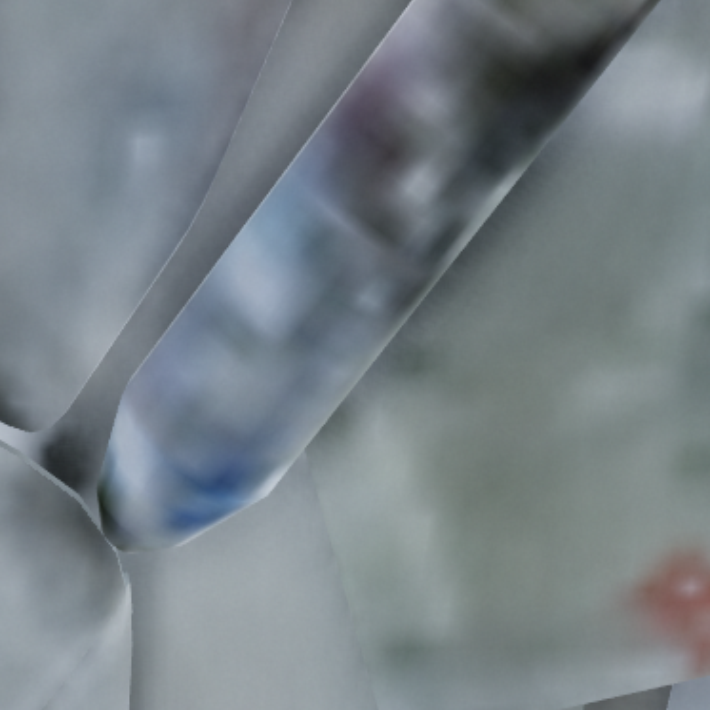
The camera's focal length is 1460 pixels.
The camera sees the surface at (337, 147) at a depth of 13 cm.
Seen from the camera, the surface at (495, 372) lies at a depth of 15 cm.
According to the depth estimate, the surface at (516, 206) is 14 cm from the camera.
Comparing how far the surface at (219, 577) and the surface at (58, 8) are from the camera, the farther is the surface at (219, 577).
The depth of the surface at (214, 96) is 13 cm.
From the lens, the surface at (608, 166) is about 14 cm away.
